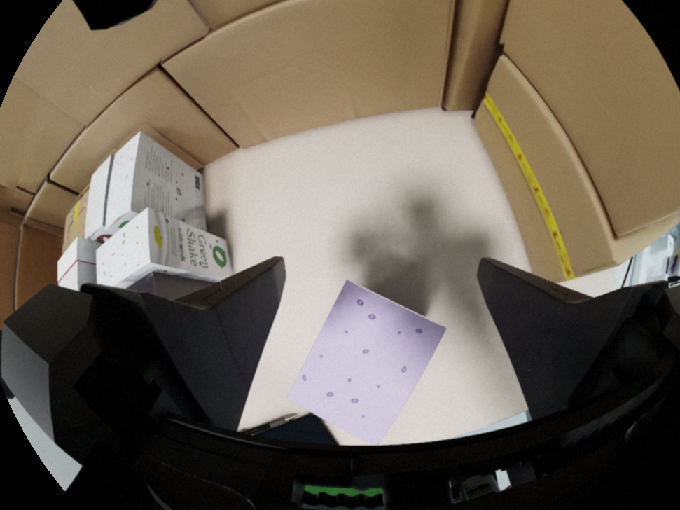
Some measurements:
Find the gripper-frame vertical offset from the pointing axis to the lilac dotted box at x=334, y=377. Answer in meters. Down 0.112 meters
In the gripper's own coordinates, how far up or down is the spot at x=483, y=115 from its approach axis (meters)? Up 0.099 meters
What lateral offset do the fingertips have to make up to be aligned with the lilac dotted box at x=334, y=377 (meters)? Left 0.030 meters
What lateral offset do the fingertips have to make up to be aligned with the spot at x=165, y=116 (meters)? Left 0.298 meters
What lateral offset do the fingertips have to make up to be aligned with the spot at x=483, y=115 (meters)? Right 0.167 meters
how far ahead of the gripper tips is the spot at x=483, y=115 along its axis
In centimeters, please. 27.2 centimeters
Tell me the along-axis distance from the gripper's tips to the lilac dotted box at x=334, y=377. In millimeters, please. 30 millimeters
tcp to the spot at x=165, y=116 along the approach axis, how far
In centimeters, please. 23.5 centimeters
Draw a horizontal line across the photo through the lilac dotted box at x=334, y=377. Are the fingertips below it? No
